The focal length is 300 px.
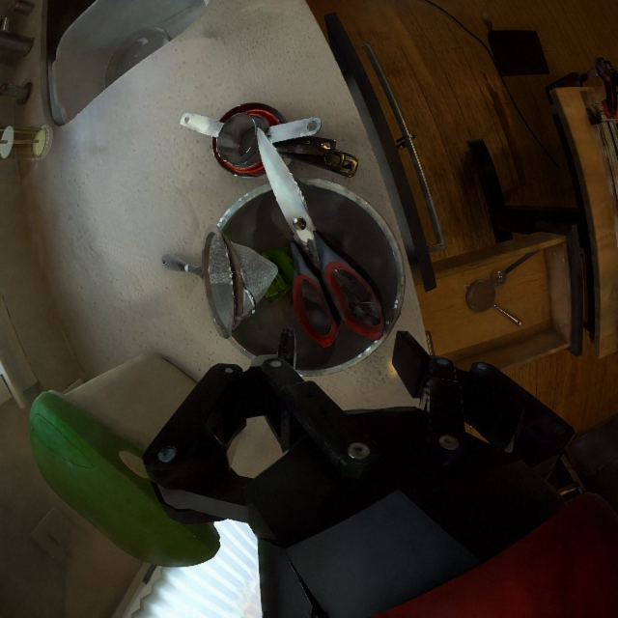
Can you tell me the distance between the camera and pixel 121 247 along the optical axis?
390mm

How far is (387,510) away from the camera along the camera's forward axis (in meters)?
0.038

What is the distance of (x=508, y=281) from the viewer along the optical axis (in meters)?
0.604

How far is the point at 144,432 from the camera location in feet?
0.968

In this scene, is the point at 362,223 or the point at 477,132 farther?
the point at 477,132

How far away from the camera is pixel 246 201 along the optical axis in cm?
26.7

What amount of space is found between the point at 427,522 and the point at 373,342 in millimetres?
265

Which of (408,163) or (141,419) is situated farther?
(408,163)

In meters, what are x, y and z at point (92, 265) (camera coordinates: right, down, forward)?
(-0.357, -0.072, 0.409)

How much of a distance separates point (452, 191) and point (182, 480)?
130.9cm

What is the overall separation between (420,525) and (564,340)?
2.598ft

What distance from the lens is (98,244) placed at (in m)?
0.396

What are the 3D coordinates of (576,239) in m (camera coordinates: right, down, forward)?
(0.553, -0.143, 0.444)

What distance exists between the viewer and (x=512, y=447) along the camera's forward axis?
81 mm

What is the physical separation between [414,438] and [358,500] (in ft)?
0.097

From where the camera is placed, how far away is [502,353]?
0.626 metres

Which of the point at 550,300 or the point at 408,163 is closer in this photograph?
the point at 550,300
